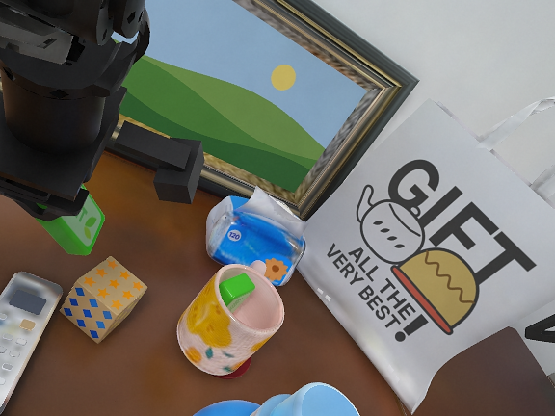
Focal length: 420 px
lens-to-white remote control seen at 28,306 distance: 16 inches
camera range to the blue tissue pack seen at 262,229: 25 inches
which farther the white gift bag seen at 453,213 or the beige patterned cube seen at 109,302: The white gift bag
